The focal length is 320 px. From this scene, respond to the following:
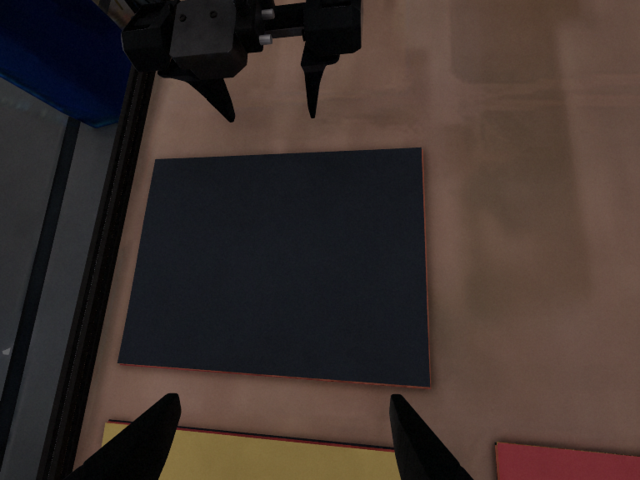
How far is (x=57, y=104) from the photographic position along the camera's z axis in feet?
4.212

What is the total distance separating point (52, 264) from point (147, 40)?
1469 millimetres

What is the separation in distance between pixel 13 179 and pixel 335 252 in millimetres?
1838

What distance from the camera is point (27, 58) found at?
1.094 metres

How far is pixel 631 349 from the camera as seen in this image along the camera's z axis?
0.265m

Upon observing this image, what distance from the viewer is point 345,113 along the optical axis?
0.365m

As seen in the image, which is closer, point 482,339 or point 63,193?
point 482,339

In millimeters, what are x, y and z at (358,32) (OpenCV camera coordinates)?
(27, -144, 226)

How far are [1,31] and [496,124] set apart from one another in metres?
1.459

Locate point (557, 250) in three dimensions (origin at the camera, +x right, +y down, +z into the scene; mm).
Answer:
(215, 9, 293)

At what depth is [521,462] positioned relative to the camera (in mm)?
254

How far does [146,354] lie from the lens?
32.6 centimetres

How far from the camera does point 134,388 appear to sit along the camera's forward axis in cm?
32.6

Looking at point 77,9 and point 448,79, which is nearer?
point 448,79

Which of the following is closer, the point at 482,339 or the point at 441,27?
the point at 482,339

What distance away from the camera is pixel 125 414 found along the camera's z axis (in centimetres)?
32.1

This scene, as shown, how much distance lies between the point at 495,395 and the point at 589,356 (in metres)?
0.084

